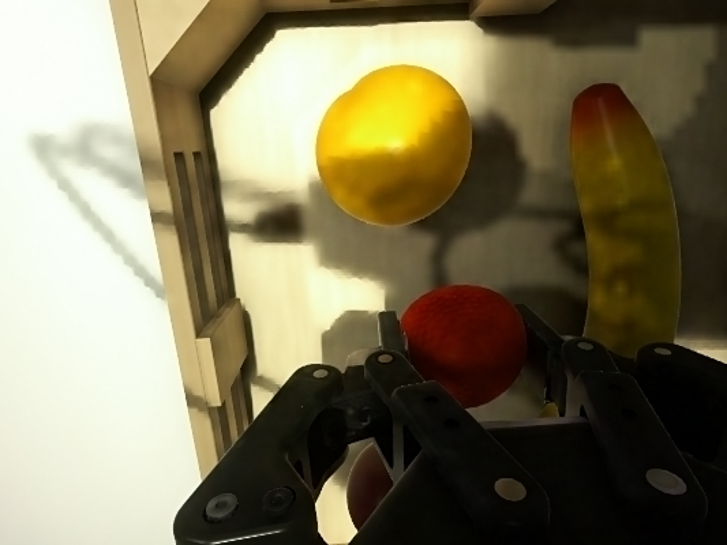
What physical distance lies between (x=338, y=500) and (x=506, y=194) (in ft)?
0.63

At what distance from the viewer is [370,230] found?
20.5cm

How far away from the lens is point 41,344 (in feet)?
0.72

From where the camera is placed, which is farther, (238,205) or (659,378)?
(238,205)

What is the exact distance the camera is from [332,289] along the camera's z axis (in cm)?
21.2

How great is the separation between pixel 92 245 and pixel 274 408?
0.525 feet

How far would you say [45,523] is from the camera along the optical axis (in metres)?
0.25

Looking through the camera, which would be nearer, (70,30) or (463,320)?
(463,320)

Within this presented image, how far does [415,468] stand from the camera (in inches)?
3.33

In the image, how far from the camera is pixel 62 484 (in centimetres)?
24.4

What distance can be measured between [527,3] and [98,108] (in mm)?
187

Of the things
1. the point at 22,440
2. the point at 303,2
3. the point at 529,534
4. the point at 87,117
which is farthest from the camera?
the point at 22,440

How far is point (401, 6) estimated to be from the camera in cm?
18.0

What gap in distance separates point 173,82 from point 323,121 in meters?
0.06

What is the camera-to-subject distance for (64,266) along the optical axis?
21.0 cm

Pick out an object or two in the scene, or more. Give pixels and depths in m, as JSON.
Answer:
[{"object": "yellow banana", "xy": [634, 297], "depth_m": 0.183}, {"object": "yellow round fruit", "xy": [420, 117], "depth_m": 0.142}]

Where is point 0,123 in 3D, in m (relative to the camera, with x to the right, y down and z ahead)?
(-0.163, -0.067, 0.191)

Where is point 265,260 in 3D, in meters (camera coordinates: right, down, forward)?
(-0.048, -0.006, 0.207)
